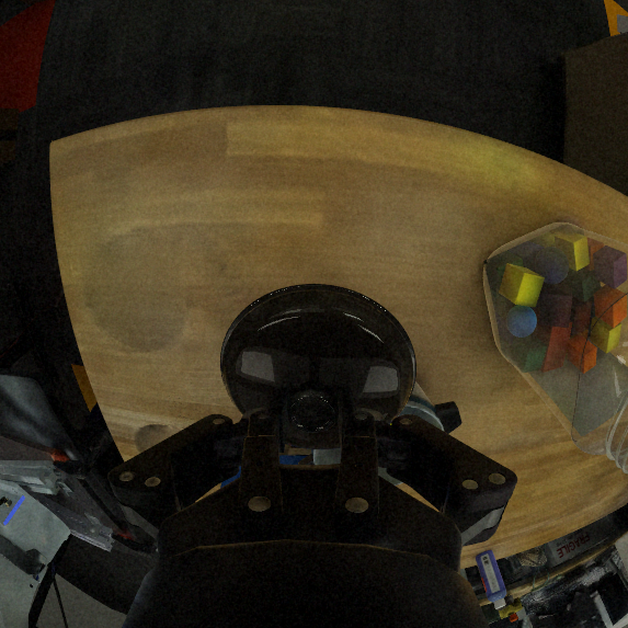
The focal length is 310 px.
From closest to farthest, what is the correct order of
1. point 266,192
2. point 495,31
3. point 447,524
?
point 447,524 < point 266,192 < point 495,31

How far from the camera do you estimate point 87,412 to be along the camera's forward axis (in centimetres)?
133.5

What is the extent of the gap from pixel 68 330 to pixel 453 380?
1529 millimetres

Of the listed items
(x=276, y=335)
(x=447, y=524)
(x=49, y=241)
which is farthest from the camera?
(x=49, y=241)

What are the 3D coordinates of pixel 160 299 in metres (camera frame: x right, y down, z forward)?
(-0.141, -0.014, 0.262)

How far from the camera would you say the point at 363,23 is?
684mm

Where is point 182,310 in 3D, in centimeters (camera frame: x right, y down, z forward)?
(-12.0, -0.4, 26.7)

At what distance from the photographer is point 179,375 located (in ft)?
0.972

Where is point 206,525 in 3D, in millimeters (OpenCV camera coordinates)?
(-29, 56, 66)

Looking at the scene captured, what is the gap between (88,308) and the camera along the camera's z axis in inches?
10.43

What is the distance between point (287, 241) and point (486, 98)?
1055 millimetres

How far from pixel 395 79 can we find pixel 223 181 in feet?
2.963

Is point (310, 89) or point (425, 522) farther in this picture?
point (310, 89)

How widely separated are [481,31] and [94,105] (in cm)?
140.5

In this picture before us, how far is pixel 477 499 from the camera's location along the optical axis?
7.1 centimetres

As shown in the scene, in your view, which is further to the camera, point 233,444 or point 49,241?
point 49,241

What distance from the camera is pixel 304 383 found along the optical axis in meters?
0.173

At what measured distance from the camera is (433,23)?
0.665 metres

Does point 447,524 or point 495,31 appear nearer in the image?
point 447,524

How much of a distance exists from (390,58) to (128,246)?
99.0cm

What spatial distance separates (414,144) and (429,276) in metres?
0.112

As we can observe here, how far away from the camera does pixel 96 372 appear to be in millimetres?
298

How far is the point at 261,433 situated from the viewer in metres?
0.111
